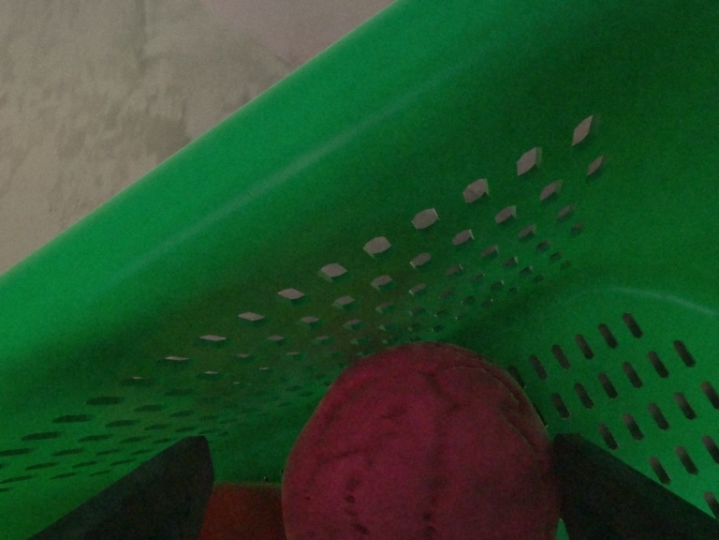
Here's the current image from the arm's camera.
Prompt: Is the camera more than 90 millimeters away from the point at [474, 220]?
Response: No

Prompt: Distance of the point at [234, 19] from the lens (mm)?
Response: 176 millimeters

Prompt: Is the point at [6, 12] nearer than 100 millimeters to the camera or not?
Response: No

